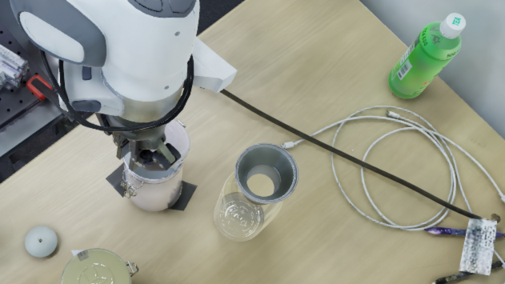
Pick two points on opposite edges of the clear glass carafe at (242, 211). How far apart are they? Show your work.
True size ≈ 8.2 cm
Edge pixels: (218, 198), (266, 225)
Size in pixels = sqrt((266 - 218)^2 + (225 - 198)^2) = 55 px
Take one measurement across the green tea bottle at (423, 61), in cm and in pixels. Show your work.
True size ≈ 6.4 cm
Edge pixels: (407, 49), (438, 72)
Size in pixels = sqrt((438 - 407)^2 + (72 - 49)^2) = 39 px
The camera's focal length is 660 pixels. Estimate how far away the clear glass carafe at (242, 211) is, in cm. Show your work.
Depth = focal length * true size / size in pixels = 660 * 8.2 / 55 = 98.4 cm
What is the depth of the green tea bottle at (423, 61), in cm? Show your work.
Depth = focal length * true size / size in pixels = 660 * 6.4 / 39 = 108.3 cm
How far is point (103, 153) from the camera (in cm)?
110.3
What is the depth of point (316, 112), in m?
1.16
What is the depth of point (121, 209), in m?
1.08
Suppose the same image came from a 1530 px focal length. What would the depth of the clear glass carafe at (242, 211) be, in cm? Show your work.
Depth = focal length * true size / size in pixels = 1530 * 8.2 / 55 = 228.1 cm
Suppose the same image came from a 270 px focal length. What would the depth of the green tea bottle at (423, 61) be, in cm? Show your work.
Depth = focal length * true size / size in pixels = 270 * 6.4 / 39 = 44.3 cm
